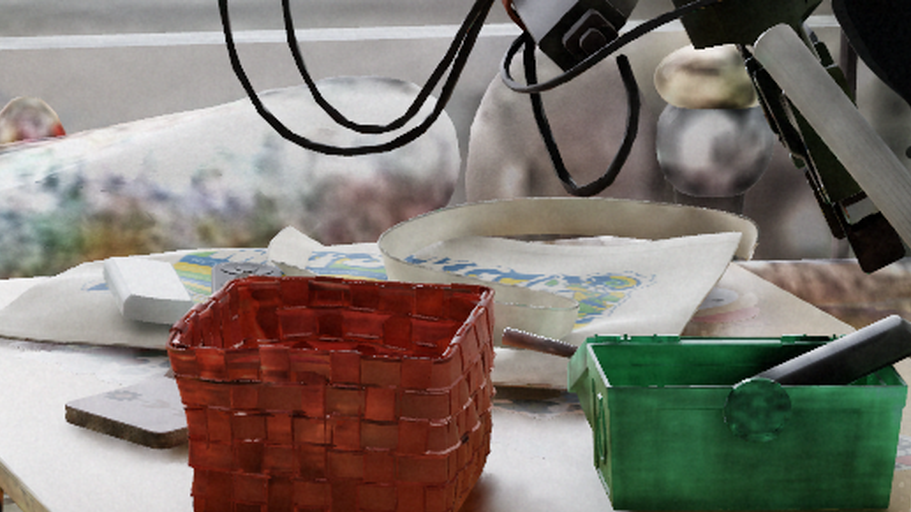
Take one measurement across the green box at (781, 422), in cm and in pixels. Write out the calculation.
True size ~ 14.5 cm
Edge pixels: (588, 422), (900, 422)
Apparent size = 900 - 588 = 312 px
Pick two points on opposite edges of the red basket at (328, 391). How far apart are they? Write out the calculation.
True size ~ 14.7 cm
Edge pixels: (179, 394), (491, 411)
Apparent size = sqrt((491 - 179)**2 + (411 - 394)**2) = 312 px
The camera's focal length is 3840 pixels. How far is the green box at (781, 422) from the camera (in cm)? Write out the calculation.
Distance = focal length * true size / apparent size = 3840 * 14.5 / 312 = 178.5 cm
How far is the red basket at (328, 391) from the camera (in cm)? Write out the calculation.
Distance = focal length * true size / apparent size = 3840 * 14.7 / 312 = 180.9 cm
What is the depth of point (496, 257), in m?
2.175
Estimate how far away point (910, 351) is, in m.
1.767
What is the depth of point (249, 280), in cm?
180.6
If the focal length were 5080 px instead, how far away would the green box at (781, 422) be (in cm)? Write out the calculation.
Distance = focal length * true size / apparent size = 5080 * 14.5 / 312 = 236.1 cm
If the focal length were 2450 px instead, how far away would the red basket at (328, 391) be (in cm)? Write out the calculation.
Distance = focal length * true size / apparent size = 2450 * 14.7 / 312 = 115.4 cm
